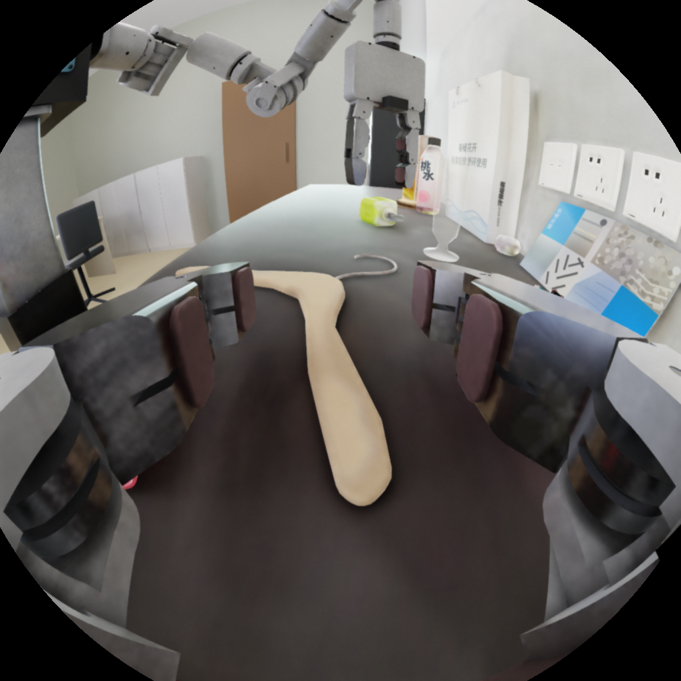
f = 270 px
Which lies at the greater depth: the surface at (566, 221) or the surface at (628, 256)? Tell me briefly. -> the surface at (566, 221)
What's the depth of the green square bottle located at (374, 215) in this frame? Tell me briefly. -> Estimated at 456 mm.
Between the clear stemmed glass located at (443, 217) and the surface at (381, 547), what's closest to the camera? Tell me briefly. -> Pretty sure it's the surface at (381, 547).
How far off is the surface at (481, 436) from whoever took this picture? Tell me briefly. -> Close to 127 mm.
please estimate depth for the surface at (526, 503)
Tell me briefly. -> Around 92 mm.
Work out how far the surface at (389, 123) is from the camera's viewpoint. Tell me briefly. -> Depth: 1034 mm.
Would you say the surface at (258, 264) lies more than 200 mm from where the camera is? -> yes
